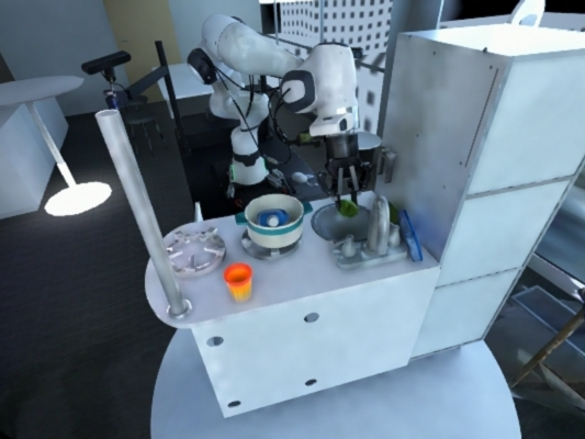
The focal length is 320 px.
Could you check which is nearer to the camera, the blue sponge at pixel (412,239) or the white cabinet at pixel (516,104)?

The white cabinet.

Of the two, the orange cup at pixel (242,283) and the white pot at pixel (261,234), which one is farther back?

The white pot.

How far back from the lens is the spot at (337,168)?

707 mm.

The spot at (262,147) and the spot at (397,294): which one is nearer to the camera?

The spot at (397,294).

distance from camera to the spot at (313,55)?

644 mm.

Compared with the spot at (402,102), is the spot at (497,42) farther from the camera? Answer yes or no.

No.

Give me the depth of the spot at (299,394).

804 mm.

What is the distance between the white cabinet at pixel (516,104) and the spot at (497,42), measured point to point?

117 mm.

